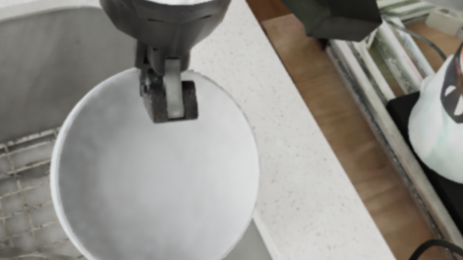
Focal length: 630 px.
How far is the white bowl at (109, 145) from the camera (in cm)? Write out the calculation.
Physical size ~ 15.7 cm
Edge pixels: (50, 176), (261, 176)
Apparent size = 261 - 50 = 211 px
Distance = focal length * physical size / apparent size = 630 * 15.7 / 211 = 46.9 cm
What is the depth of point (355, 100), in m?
0.89
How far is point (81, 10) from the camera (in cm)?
70.2
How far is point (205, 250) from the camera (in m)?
0.48
